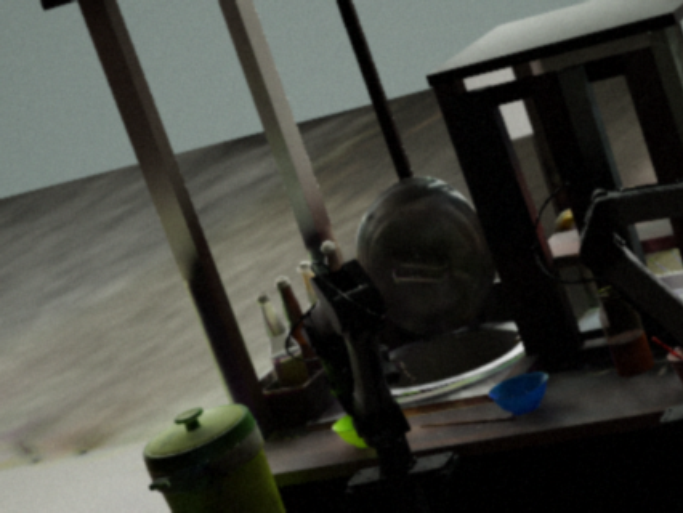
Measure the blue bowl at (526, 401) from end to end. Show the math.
True size ~ 10.2 cm
Endpoints: (498, 405), (546, 382)
Apparent size = sqrt((546 - 498)**2 + (405 - 382)**2) = 53 px
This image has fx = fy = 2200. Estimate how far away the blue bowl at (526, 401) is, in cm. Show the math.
Depth = focal length * true size / apparent size = 2200 * 10.2 / 53 = 423.4 cm
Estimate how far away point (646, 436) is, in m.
4.228
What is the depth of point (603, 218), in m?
3.710
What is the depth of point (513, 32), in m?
4.451
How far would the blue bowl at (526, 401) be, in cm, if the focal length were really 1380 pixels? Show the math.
Depth = focal length * true size / apparent size = 1380 * 10.2 / 53 = 265.6 cm
